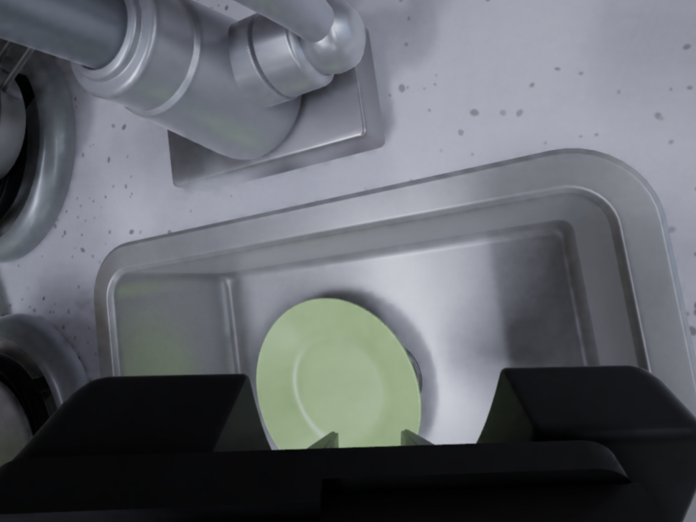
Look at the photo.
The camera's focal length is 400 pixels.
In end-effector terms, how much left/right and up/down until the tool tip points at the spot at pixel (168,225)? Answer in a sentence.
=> For a straight-on approach to the spot at pixel (168,225), shift the end effector 9.2 centimeters left and 5.7 centimeters up.
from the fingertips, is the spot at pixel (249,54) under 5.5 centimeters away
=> no
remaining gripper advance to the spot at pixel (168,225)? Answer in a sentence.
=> Projected onto the approach axis, the distance from the fingertips to the spot at pixel (168,225) comes to 7.2 centimeters.
